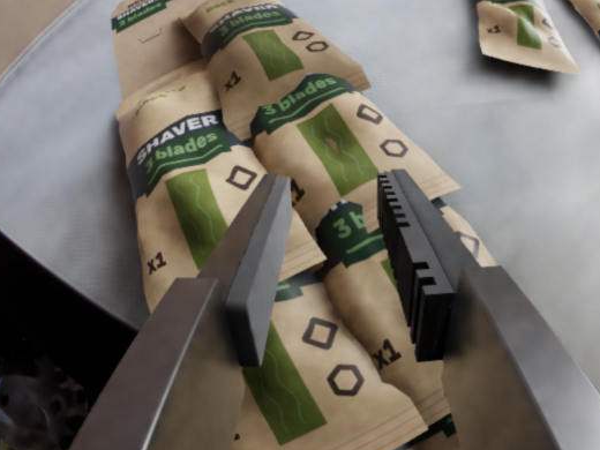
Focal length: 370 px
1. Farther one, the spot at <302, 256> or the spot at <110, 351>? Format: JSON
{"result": "spot at <110, 351>"}
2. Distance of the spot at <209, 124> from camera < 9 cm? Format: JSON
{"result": false}
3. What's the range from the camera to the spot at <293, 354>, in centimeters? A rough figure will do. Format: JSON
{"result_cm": 11}
